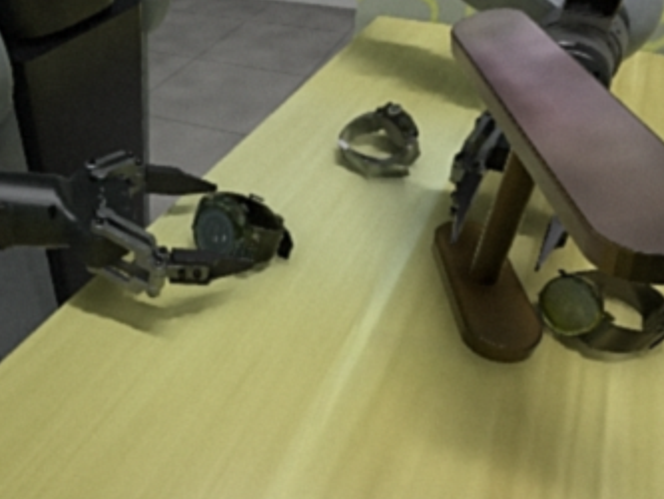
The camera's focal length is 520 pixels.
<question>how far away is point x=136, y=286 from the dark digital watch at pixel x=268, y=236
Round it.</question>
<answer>4 in</answer>
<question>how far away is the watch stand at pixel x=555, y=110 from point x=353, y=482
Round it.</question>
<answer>8 in</answer>
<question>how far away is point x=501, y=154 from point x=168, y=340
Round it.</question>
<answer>11 in</answer>
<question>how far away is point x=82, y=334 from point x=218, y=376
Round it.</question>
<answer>4 in</answer>
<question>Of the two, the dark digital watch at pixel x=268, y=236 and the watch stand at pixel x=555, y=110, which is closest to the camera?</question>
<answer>the watch stand</answer>
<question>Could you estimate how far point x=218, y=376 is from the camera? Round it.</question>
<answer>12 in</answer>
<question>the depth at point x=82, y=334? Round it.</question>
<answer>13 in</answer>
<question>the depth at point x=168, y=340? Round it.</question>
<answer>13 in</answer>
